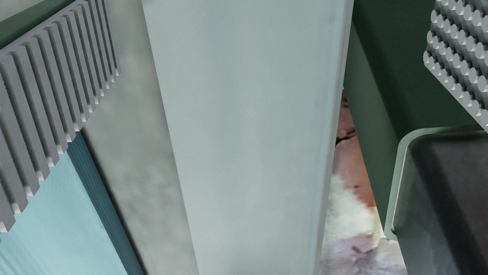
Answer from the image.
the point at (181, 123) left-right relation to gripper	Left
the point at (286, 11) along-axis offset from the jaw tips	1.5 centimetres
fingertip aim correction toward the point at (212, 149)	2.0 centimetres to the left and 6.0 centimetres down
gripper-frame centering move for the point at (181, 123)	3.1 centimetres to the left and 4.7 centimetres down
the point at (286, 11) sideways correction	0.6 centimetres to the right
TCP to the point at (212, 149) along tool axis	2.5 centimetres
